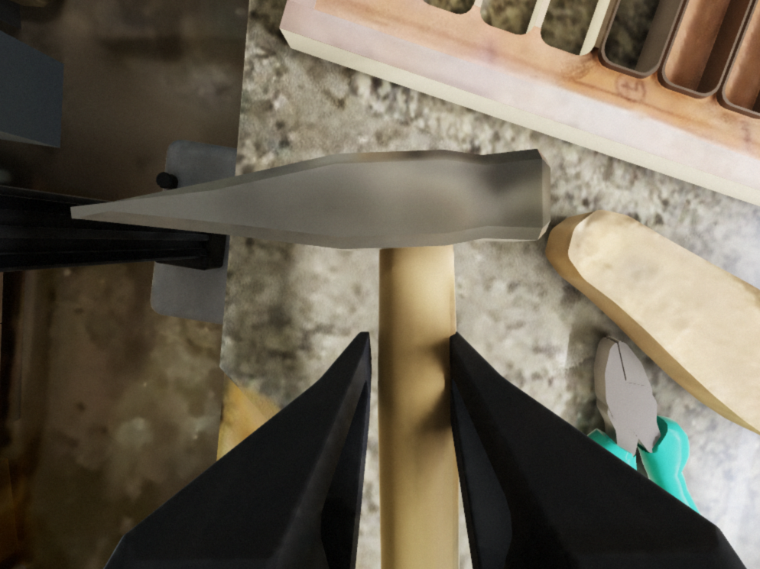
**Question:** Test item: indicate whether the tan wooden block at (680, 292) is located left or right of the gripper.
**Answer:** right

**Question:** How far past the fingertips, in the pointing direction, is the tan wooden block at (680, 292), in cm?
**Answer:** About 2.4 cm along the axis.

